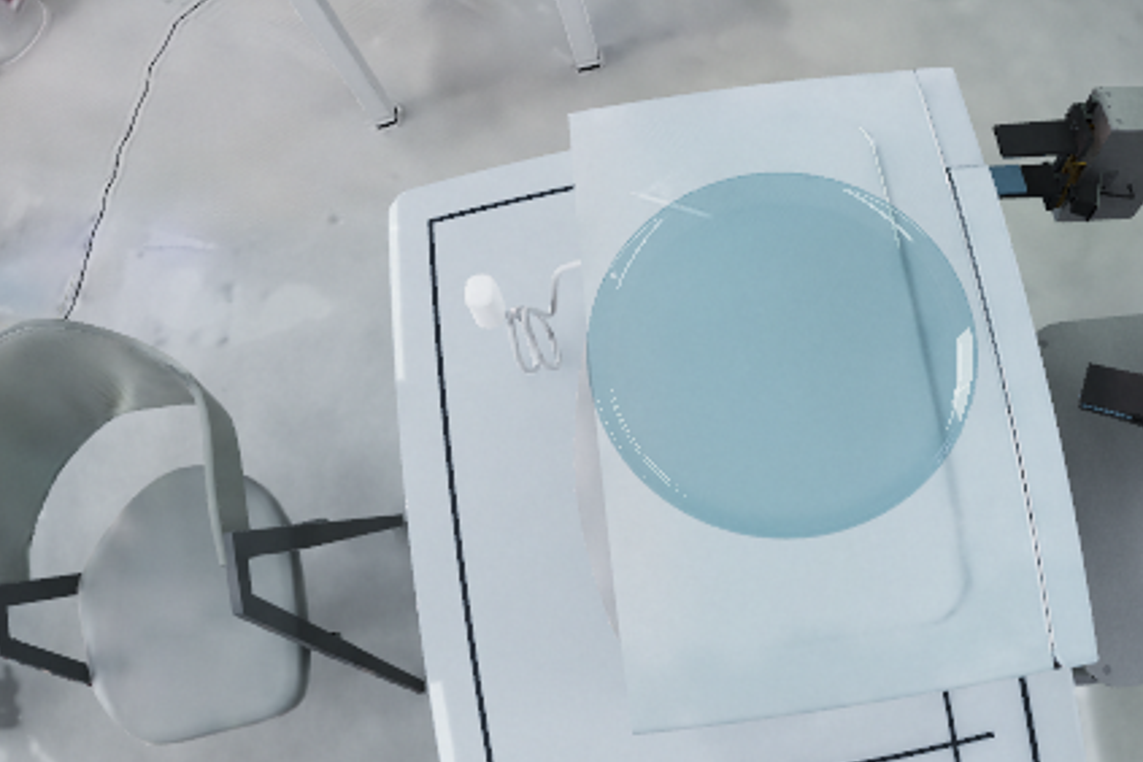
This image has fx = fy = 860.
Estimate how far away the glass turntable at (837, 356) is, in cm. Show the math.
True size ≈ 24.8 cm
Edges: (586, 356), (978, 356)
Size in the image = 978 - 586 = 392 px
Distance from the camera = focal length · true size / size in the image = 860 · 24.8 / 392 = 54.4 cm
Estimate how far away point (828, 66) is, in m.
1.772
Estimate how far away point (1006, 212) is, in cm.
166.6
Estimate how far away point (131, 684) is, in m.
1.151
